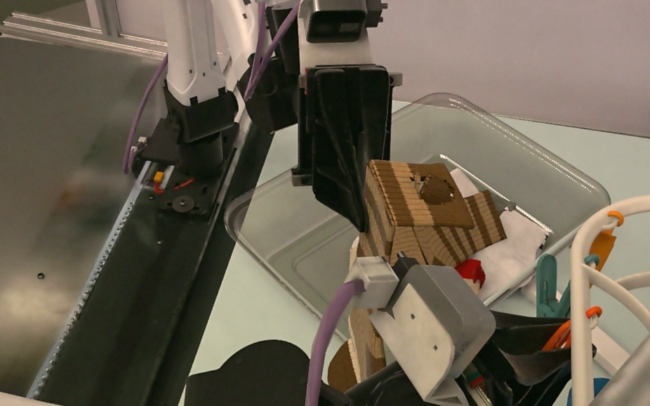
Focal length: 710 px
How far does the camera sit from the white hanger seen at (587, 271)? Roughly is fine.
0.44 m
How far off is the brown striped sock seen at (408, 203) from whoever took this picture? Roughly is fine.
0.45 m
Say the depth of the spot at (127, 39). Roughly is fine.
1.27 m
Hey, which is nearer the camera, the spot at (60, 148) or the spot at (475, 337)?
The spot at (475, 337)
Less than 0.9 m from the camera: is that where the spot at (525, 350) is? (yes/no)
Yes
Looking at this photo, what's the depth of the spot at (210, 185)? Roughly is fine.
0.99 m
depth of the spot at (122, 187)
Roughly is fine.
1.01 m
distance camera the spot at (41, 228)
Roughly is fine.
0.95 m
